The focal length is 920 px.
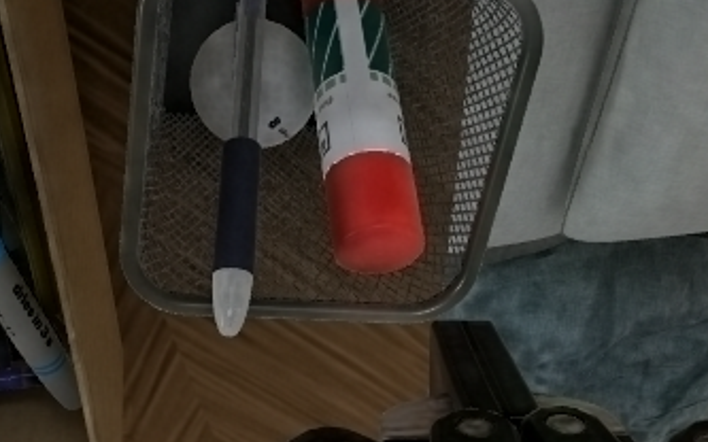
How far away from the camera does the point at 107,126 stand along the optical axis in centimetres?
32.9

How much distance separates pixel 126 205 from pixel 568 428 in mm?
136

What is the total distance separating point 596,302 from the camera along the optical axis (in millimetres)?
1015

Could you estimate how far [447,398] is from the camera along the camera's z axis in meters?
0.145

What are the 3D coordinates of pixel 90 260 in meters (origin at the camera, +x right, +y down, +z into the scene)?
(-0.085, 0.013, 0.294)

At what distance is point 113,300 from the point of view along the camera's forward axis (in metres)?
0.359

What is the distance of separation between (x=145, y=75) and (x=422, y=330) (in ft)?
0.737

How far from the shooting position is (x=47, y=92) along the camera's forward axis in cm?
24.3

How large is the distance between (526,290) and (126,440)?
2.190 ft

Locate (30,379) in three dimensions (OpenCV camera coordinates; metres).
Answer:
(-0.117, 0.057, 0.329)

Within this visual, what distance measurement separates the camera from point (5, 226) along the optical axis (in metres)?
0.291

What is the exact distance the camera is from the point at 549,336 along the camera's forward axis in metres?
1.020

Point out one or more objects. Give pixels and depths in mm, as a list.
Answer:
- dark blue pen (241,179): 253 mm
- wire basket (194,5): 315 mm
- marker (49,368): 305 mm

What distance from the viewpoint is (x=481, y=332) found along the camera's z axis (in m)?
0.162

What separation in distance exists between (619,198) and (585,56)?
0.397 feet
